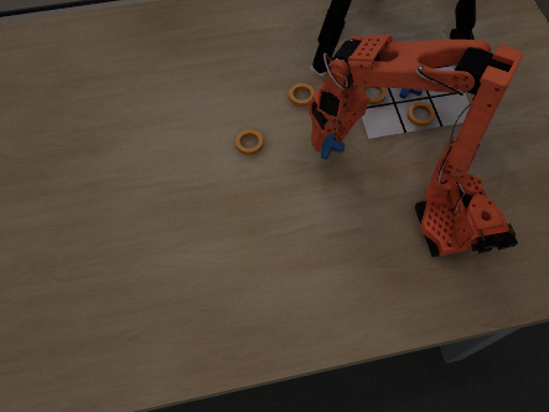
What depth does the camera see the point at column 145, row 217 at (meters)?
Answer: roughly 0.650 m
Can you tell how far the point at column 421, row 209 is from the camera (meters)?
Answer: roughly 0.622 m
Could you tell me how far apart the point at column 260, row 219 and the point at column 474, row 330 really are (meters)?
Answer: roughly 0.317 m
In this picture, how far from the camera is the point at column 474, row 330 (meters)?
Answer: roughly 0.552 m
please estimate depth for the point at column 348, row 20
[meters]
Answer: roughly 0.828 m
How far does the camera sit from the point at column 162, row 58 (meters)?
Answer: roughly 0.798 m
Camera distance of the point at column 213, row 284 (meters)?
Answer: roughly 0.597 m
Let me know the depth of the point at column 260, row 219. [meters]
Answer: roughly 0.641 m
